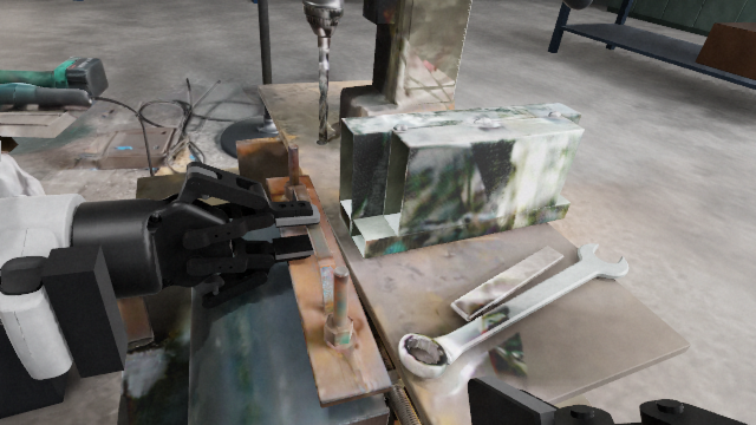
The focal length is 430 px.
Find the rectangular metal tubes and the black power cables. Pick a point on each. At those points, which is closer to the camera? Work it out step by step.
Rectangular metal tubes: at (470, 165), depth ~ 40.0 cm
Black power cables: at (176, 151), depth ~ 172.5 cm
Depths: 40.0 < 172.5
Closer: rectangular metal tubes
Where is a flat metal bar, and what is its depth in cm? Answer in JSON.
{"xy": [503, 289], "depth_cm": 38.9}
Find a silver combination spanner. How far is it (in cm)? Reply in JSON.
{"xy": [585, 267], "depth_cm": 42.7}
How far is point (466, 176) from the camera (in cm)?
40.5
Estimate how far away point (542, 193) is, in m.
0.466
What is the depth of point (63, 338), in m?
0.264
